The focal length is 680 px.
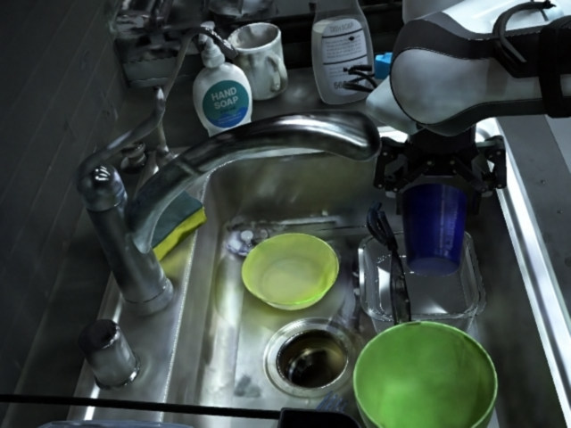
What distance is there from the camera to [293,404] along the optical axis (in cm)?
78.4

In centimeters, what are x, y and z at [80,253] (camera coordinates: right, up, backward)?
(-25.2, -4.9, -83.7)

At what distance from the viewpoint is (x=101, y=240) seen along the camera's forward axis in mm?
683

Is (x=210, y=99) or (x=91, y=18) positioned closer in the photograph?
(x=210, y=99)

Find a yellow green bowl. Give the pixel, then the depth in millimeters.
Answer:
[288,285], 907 millimeters

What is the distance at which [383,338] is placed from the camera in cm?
73.5

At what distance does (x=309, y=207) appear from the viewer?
983 mm

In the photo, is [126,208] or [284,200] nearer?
[126,208]

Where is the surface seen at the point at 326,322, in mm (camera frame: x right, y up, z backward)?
(53, -138, -868)

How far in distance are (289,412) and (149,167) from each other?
56.6cm

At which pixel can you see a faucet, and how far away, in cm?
[90, 176], 63.5 cm

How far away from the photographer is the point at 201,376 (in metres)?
0.796

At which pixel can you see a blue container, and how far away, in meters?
(431,216), 0.806 meters

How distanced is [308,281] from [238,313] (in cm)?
10.2

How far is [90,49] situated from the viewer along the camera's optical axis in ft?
3.215

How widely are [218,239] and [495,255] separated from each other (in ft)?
1.224

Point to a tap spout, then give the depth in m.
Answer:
(347,141), 0.608 m

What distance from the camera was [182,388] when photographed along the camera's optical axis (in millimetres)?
723

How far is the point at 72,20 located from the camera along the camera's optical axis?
927mm

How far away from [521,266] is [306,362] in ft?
0.998

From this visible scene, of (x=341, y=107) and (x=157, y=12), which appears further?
(x=157, y=12)

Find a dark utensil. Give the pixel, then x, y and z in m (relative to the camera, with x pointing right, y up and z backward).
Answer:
[389, 240], at (0.131, -0.033, -0.854)
